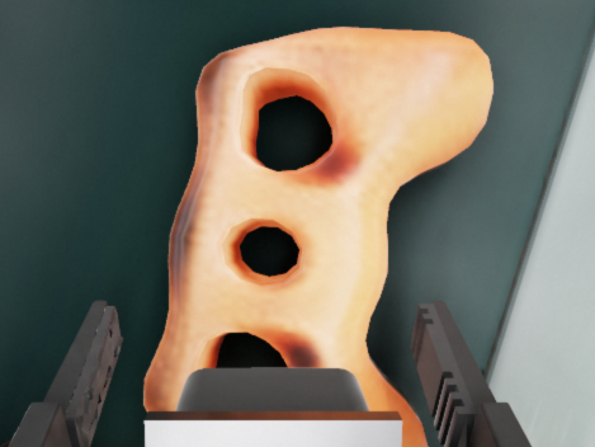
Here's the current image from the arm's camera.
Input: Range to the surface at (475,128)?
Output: 15.0 cm
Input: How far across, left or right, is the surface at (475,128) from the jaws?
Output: right by 5.7 cm
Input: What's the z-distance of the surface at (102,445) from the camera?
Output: 19.4 cm
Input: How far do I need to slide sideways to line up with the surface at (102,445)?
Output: left by 5.9 cm
